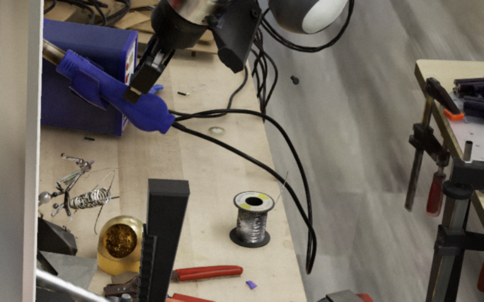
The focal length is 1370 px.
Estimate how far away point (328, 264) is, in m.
3.542
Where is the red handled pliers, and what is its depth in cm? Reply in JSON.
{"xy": [186, 272], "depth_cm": 172.1}
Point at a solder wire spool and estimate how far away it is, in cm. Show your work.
Position in the image: (247, 226)
Opposite edges: (233, 200), (270, 210)
Size in pixels = sqrt((270 - 233)^2 + (210 - 200)^2) = 38 px
True size ≈ 5.1 cm
Distance from the camera = focal length * true size / size in pixels = 1370 * 5.1 / 38 = 183.9 cm
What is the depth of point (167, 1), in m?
1.820
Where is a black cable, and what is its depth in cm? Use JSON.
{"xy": [213, 116], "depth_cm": 211.2}
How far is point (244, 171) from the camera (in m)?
1.995
